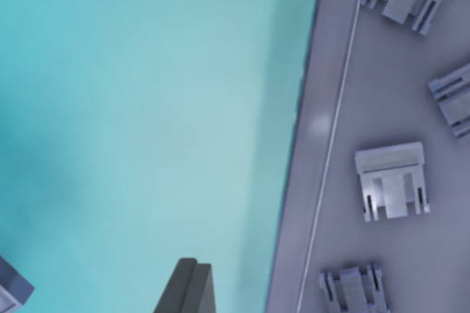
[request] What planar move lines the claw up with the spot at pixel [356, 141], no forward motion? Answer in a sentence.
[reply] Move 3mm to the right and 20mm up to align with the spot at pixel [356, 141].
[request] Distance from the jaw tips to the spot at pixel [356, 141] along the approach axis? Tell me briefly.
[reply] Something like 46mm.
